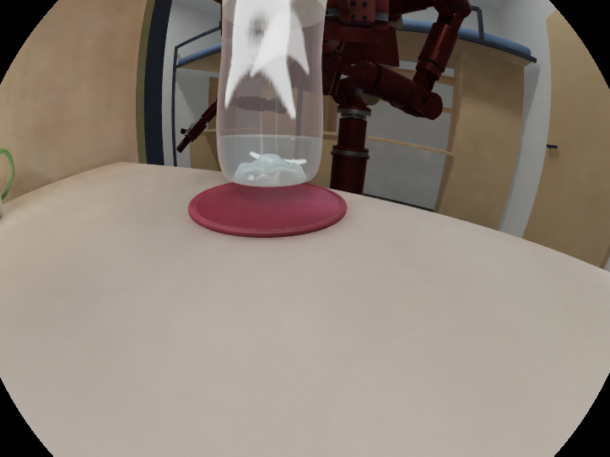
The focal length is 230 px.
the bottle at (254,39) camera range: 7.5 centimeters
the dark red round coaster at (258,219) depth estimate: 10.3 centimeters
the spot at pixel (383,47) behind the spot at pixel (384,2) (depth): 42.5 centimeters
